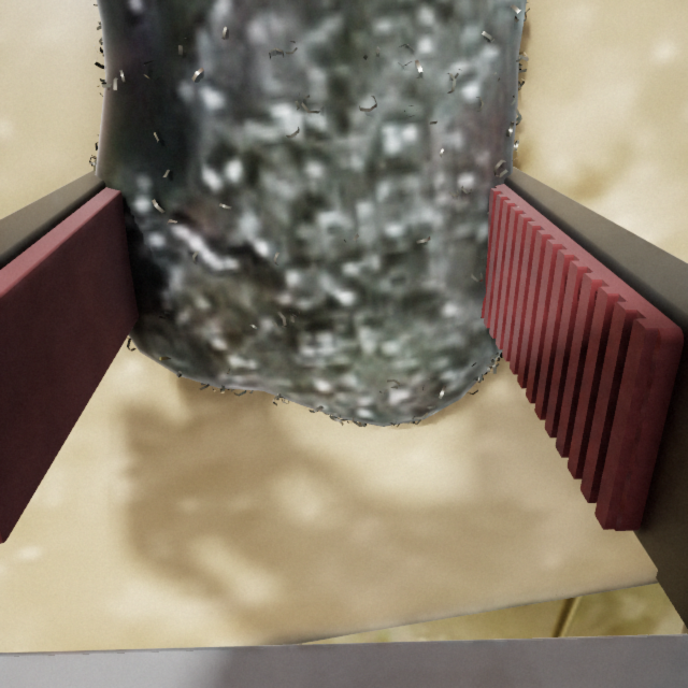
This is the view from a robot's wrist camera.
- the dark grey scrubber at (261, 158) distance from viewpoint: 0.10 m
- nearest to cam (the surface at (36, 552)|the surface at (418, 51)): the surface at (418, 51)
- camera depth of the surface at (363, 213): 0.10 m
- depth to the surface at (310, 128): 0.10 m
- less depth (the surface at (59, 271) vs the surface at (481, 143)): the surface at (59, 271)
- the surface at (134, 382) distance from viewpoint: 0.14 m
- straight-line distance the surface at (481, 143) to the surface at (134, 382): 0.08 m
